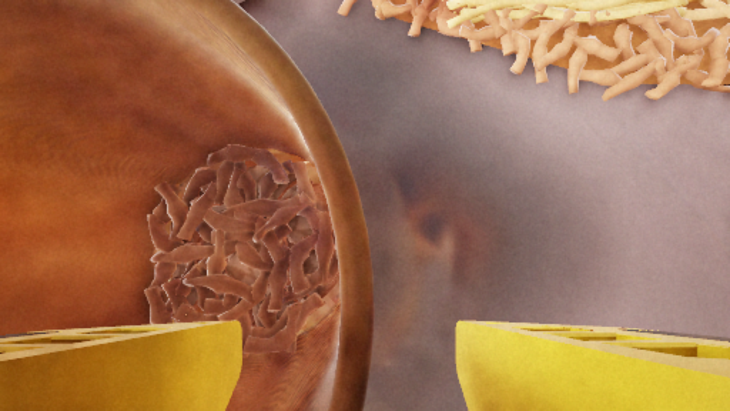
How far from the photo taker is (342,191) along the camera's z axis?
7.9 centimetres

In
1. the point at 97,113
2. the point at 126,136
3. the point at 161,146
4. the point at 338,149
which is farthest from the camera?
the point at 161,146

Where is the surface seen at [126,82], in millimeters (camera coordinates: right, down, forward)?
(-144, -74, 164)

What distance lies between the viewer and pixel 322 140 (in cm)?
8.0

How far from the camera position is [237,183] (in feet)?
0.811

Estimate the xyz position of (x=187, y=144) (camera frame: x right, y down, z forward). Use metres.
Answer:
(-0.159, -0.054, 0.244)

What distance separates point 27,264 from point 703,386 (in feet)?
0.991

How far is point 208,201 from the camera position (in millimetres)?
247

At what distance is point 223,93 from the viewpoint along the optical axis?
0.174 m

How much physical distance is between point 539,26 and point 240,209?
365 mm

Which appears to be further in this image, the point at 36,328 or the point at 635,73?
the point at 635,73

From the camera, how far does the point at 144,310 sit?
0.248 m

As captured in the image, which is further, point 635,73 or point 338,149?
point 635,73

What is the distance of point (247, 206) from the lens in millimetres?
239

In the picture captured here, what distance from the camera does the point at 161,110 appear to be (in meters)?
0.196

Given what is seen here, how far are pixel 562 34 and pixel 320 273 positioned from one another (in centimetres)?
35.9

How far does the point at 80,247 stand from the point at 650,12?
1.893 feet
